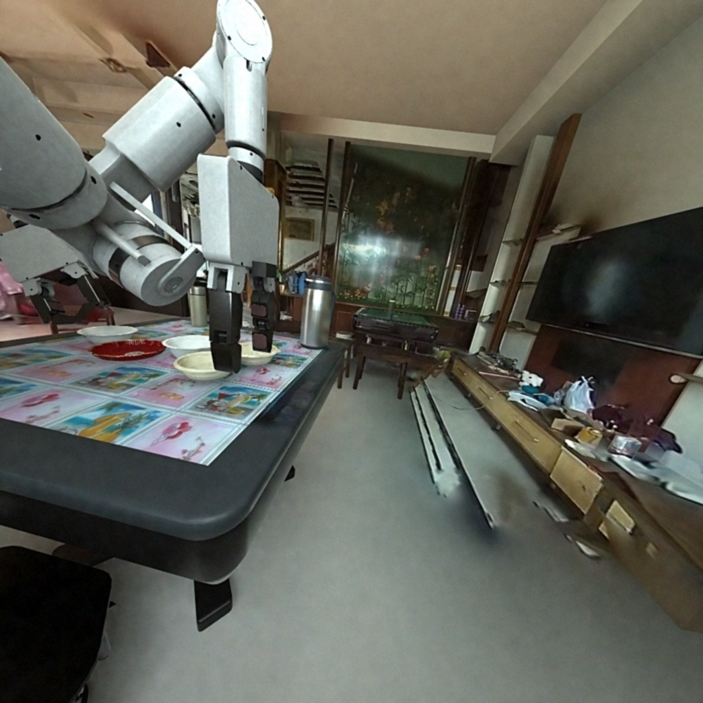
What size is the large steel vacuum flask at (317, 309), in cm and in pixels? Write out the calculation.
Actual size ≈ 28.6 cm
Endpoints: (315, 350), (320, 280)
Size in the image = √((320 - 315)² + (350 - 280)²) = 70 px
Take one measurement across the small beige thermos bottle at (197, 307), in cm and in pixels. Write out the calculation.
Actual size ≈ 15.2 cm
Endpoints: (197, 294), (199, 327)
Size in the image = √((199 - 197)² + (327 - 294)²) = 33 px
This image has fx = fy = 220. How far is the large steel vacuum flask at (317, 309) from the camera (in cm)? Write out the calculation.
Depth = focal length × actual size / size in the image = 220 × 28.6 / 70 = 89.9 cm
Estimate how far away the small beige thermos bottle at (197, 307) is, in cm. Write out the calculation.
Depth = focal length × actual size / size in the image = 220 × 15.2 / 33 = 101.3 cm
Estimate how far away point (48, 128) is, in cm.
17.2
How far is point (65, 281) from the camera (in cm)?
60.8
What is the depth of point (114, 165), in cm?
28.4
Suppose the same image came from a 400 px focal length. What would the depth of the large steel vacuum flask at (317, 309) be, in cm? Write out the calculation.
Depth = focal length × actual size / size in the image = 400 × 28.6 / 70 = 163.4 cm
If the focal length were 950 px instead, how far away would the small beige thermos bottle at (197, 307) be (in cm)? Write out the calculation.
Depth = focal length × actual size / size in the image = 950 × 15.2 / 33 = 437.6 cm
